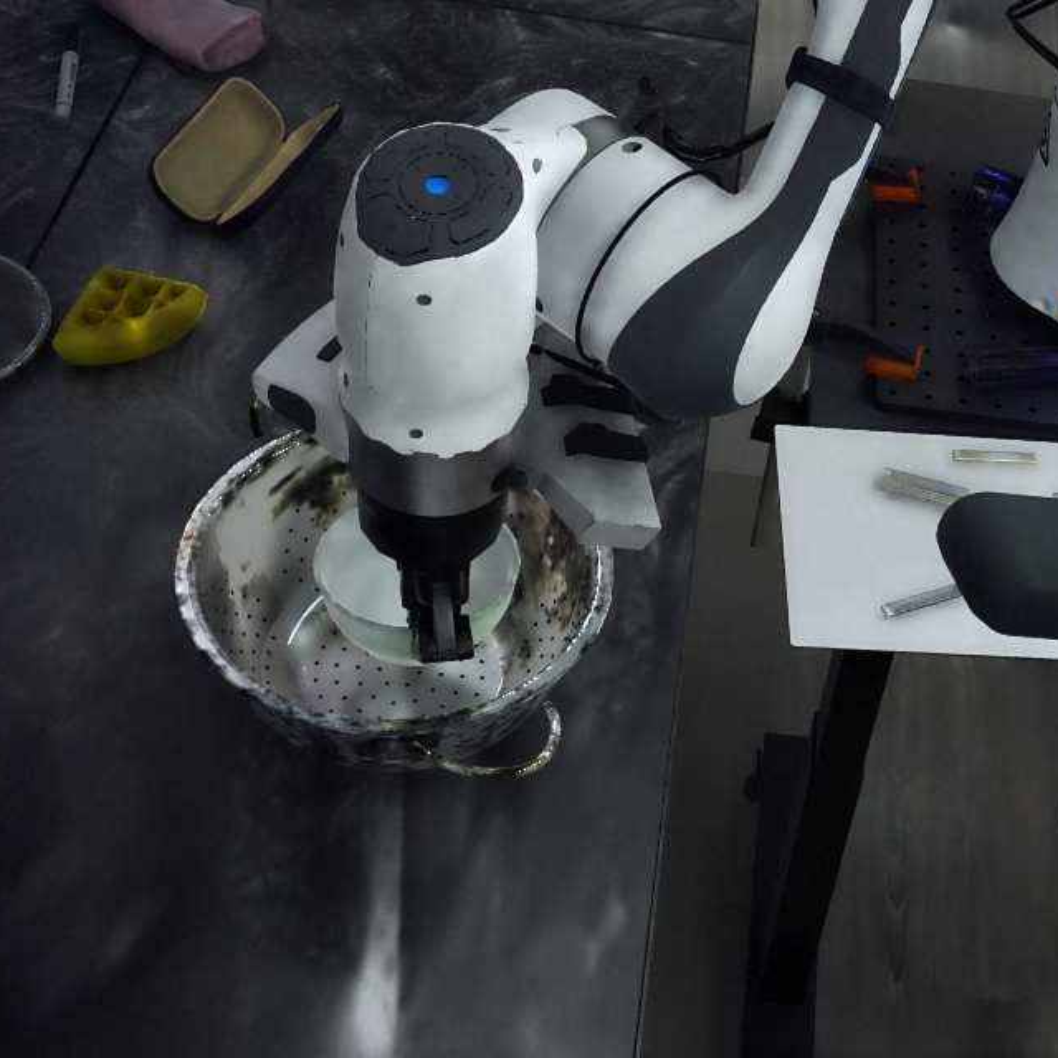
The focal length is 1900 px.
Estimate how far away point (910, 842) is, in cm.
242.7
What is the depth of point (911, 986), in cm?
228.1
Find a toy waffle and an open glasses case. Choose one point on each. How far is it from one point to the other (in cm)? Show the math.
Toy waffle: at (116, 303), depth: about 131.6 cm
Open glasses case: at (223, 181), depth: about 146.6 cm
Gap across the image: about 11.7 cm
Depth gap = 146.6 - 131.6 = 15.0 cm
Total distance = sqrt(gap across the image^2 + depth gap^2) = sqrt(11.7^2 + 15.0^2) = 19.0 cm
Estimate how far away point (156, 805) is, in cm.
107.9
